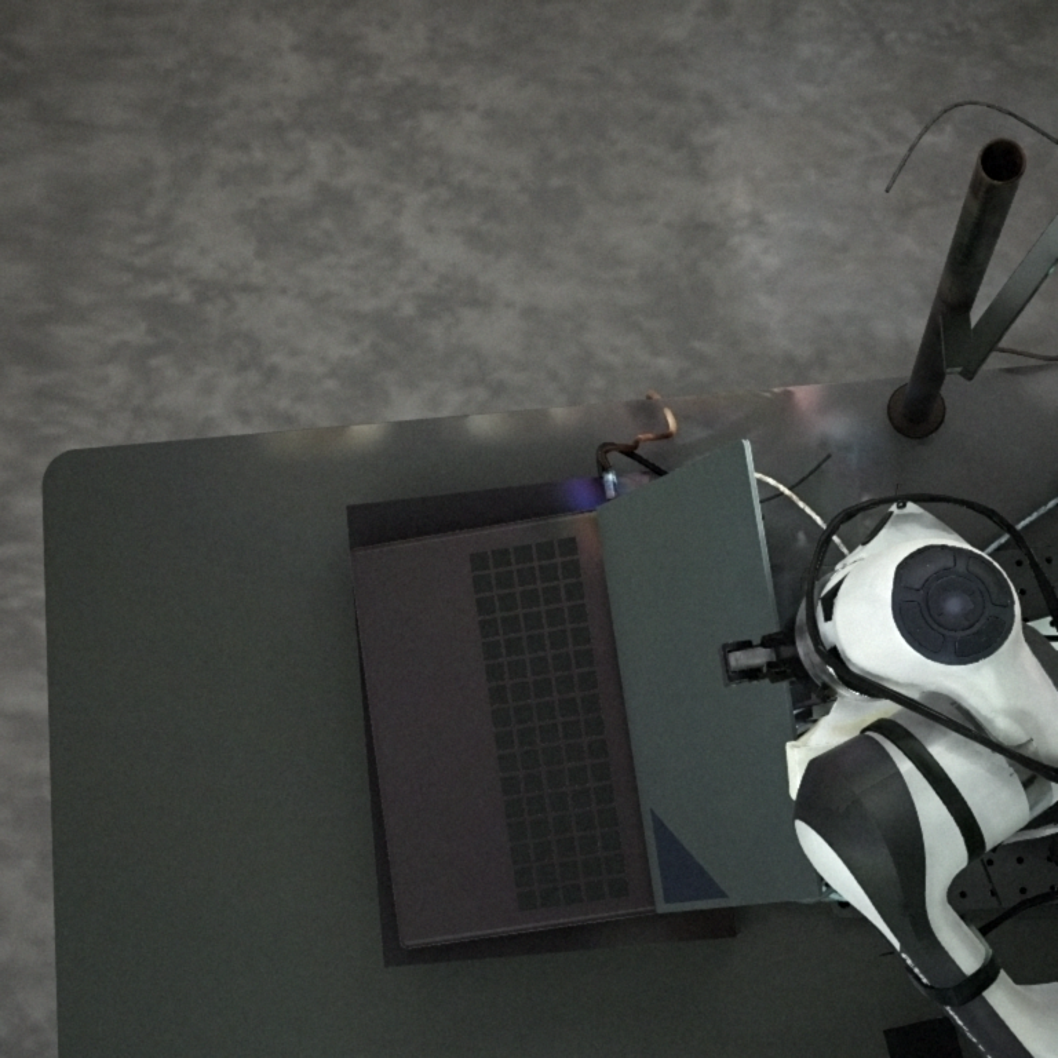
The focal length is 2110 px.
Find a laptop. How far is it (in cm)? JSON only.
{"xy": [602, 664], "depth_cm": 175.5}
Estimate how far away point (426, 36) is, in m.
2.971
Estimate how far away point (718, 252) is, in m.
2.863
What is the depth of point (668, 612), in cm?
167.5
